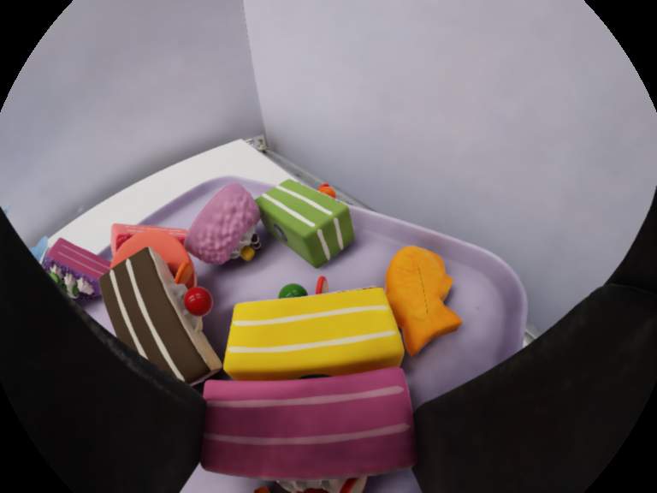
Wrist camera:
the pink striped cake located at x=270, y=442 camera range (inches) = 2.1
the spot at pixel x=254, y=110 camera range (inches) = 18.9
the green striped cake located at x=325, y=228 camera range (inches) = 5.3
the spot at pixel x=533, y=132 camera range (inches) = 3.9
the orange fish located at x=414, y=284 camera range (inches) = 4.4
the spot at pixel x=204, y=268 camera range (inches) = 6.2
